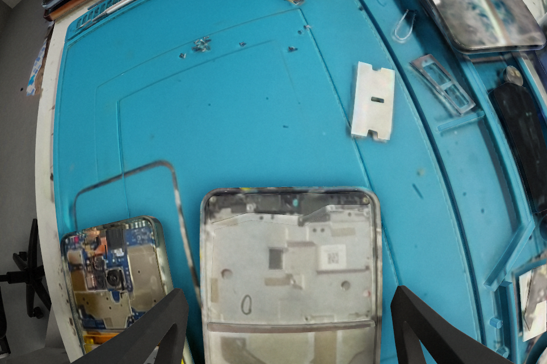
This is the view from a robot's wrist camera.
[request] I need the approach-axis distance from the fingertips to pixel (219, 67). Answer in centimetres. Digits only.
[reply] 8.2
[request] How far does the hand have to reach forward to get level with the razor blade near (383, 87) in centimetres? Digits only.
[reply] 6.3
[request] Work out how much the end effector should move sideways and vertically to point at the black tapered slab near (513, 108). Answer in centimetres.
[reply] right by 12.0, up by 7.5
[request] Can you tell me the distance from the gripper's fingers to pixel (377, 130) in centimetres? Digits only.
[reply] 8.5
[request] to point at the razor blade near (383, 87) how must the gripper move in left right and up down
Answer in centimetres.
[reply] right by 4.7, up by 7.5
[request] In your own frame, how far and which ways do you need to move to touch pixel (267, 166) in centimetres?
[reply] left by 1.0, up by 3.9, forward by 4.5
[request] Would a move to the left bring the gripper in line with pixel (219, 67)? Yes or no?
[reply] yes
